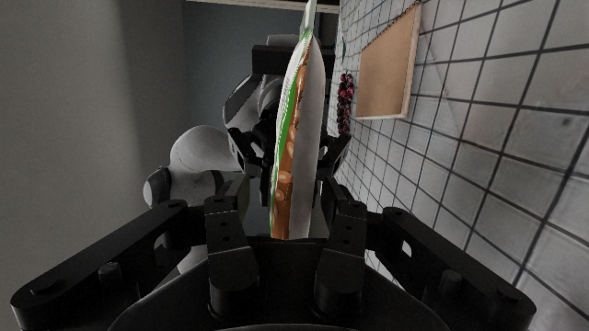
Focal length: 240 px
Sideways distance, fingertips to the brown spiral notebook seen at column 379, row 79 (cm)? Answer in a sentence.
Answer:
Measured sideways from the fingers, the position of the brown spiral notebook seen at column 379, row 79 is 16.3cm right.
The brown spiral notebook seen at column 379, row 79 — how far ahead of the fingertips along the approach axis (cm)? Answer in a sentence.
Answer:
Along where the gripper points, the separation between its tips and the brown spiral notebook seen at column 379, row 79 is 29.6cm.
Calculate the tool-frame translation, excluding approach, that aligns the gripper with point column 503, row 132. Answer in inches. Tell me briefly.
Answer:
It's 7.0in right and 1.1in up in the gripper's frame.
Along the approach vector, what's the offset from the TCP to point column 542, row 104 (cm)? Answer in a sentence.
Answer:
Measured along the approach axis, the fingertips are short of point column 542, row 104 by 2.5cm.
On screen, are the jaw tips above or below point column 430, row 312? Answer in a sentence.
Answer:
The jaw tips appear above point column 430, row 312 in the picture.
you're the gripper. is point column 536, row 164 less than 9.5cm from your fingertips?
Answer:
Nope.
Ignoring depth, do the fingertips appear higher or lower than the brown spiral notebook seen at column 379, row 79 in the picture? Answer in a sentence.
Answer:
The fingertips are lower in the picture.
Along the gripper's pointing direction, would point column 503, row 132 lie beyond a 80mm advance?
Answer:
Nope.
